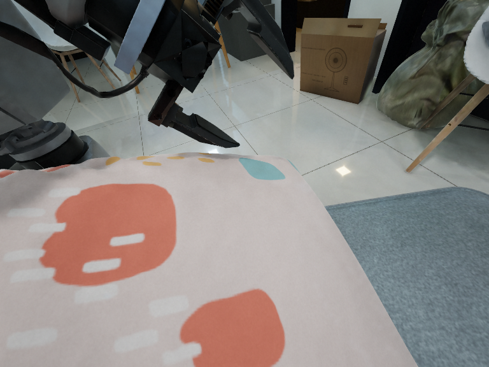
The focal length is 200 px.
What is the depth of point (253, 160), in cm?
23.0
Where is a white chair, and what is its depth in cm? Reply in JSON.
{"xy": [478, 70], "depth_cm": 59.6}
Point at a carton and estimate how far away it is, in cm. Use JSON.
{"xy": [350, 71], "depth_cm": 125.6}
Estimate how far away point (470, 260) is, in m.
0.298
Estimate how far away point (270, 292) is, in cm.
13.4
